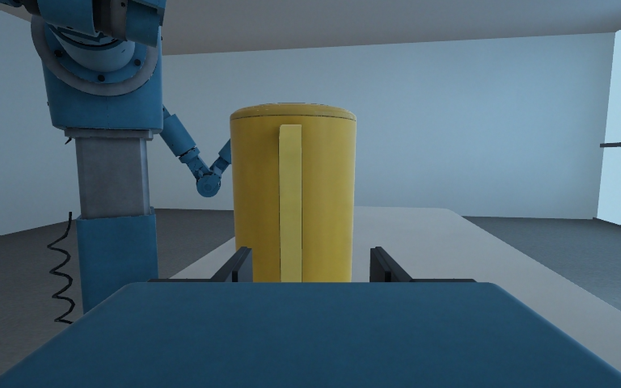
1. Sideways, where's the spot at pixel (48, 21) compared to the fingertips?
Roughly 27.1 centimeters to the left.
2. Tell me the along-axis distance from the gripper's tips to the yellow jug lid located at (284, 107).
13.1 centimeters from the fingertips.
3. Lining up with the yellow jug lid located at (284, 107) — what's the left/right and up/down move for the gripper?
2.6 centimeters to the left and 11.3 centimeters up.
4. What's the tool-frame vertical offset between the gripper's line and the spot at pixel (334, 210)?
A correction of 0.9 centimeters up.
